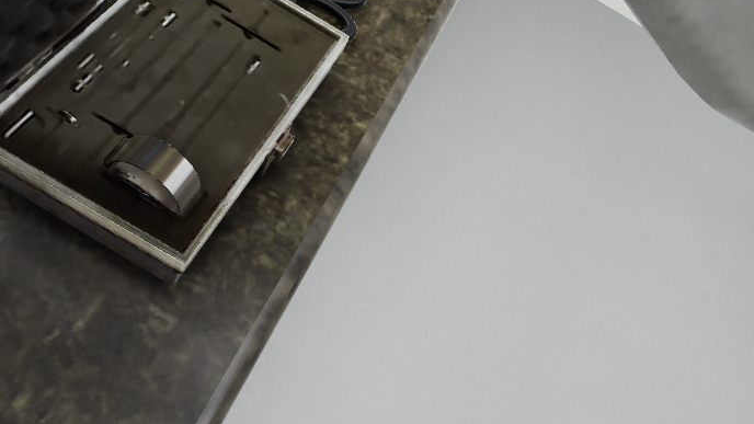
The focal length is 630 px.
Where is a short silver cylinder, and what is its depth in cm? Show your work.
Position in the image: (183, 187)
Endpoints: (122, 147), (196, 191)
Apparent span = sqrt((196 - 122)^2 + (191 - 147)^2) = 86 px
Physical span ≈ 4.5 cm
Distance from the camera = focal length * physical span / apparent span = 630 * 4.5 / 86 = 33.0 cm
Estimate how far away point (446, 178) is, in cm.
165.4
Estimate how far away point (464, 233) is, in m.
1.584
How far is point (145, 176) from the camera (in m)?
0.351
